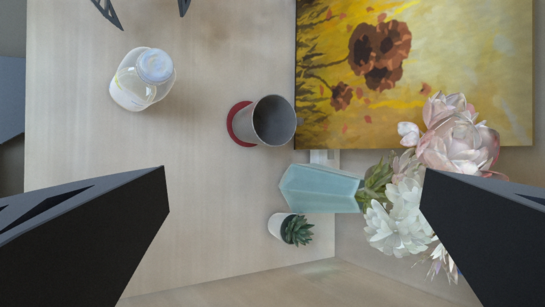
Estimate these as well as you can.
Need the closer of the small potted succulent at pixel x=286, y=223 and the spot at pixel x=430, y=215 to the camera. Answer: The spot at pixel x=430, y=215
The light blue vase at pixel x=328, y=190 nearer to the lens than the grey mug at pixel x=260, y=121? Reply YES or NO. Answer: YES
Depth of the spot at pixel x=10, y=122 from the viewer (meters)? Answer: 1.015 m
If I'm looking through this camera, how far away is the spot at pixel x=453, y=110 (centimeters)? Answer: 37.3 cm
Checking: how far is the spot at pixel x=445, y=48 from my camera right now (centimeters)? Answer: 48.2 cm
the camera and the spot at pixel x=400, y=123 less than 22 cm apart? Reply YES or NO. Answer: NO
